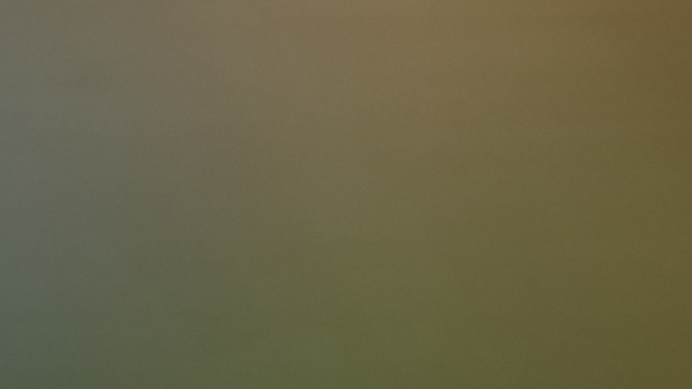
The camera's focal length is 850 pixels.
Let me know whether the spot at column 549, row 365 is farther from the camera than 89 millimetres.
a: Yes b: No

a

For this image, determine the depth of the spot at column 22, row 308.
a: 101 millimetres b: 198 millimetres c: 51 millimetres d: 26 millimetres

b

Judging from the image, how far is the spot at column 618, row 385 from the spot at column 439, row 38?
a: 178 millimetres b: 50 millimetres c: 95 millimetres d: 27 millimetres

c

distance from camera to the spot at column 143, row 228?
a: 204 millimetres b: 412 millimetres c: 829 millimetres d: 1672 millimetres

a

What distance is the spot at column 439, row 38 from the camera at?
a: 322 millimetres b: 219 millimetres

b

